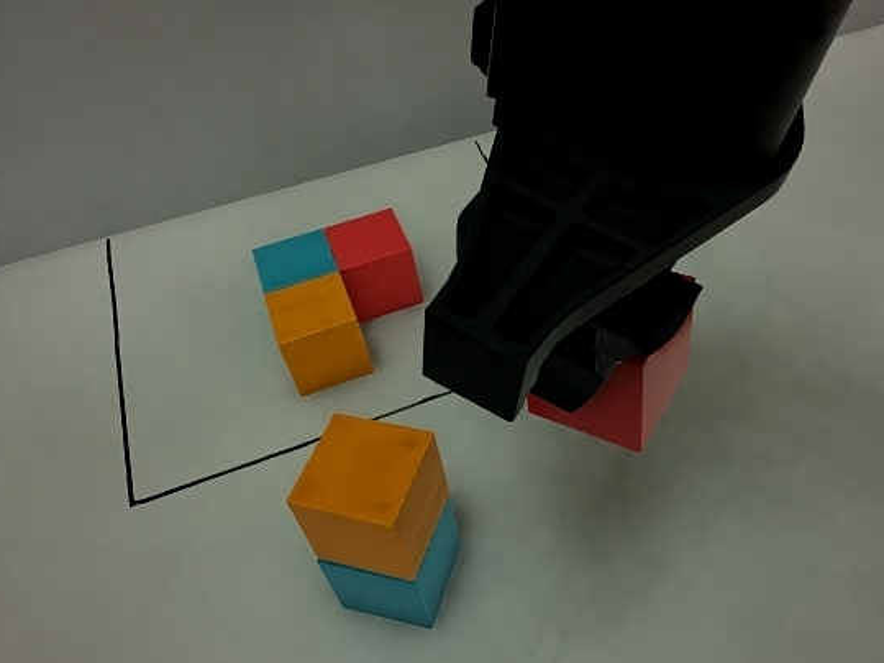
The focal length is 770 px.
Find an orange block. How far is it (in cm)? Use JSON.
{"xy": [391, 525], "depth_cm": 25.1}
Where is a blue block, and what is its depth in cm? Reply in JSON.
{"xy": [369, 599], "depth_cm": 30.4}
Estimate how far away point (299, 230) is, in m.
0.492
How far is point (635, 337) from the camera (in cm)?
16.3
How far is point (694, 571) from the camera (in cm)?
31.7
